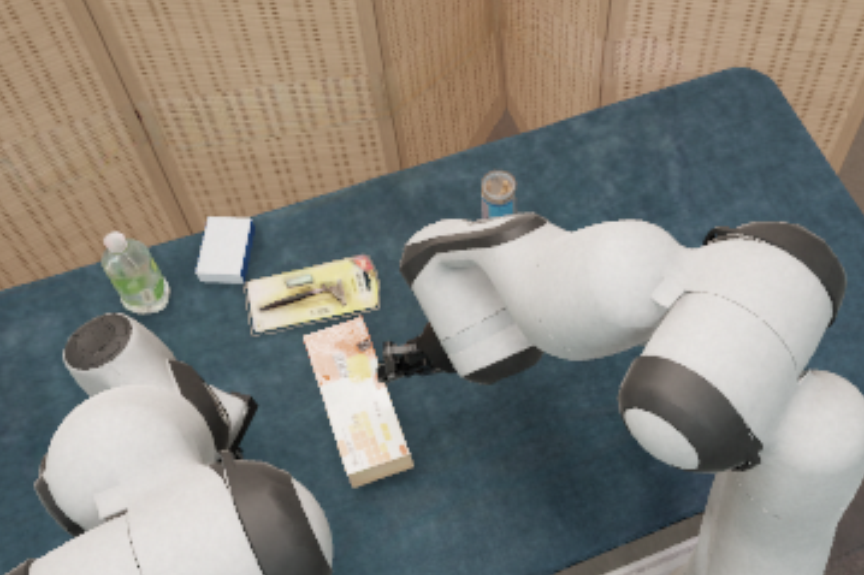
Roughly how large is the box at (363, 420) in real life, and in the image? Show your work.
True size: about 23.1 cm
Opposite edges: (331, 327), (382, 475)
Size in pixels = sqrt((382 - 331)^2 + (475 - 327)^2) = 157 px
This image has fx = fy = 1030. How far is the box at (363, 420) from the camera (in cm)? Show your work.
Distance = focal length * true size / size in pixels = 1030 * 23.1 / 157 = 151.5 cm
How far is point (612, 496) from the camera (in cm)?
144.2
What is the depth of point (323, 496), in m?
1.42
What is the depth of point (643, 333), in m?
0.81
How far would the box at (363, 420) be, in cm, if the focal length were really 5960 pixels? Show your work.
Distance = focal length * true size / size in pixels = 5960 * 23.1 / 157 = 876.9 cm
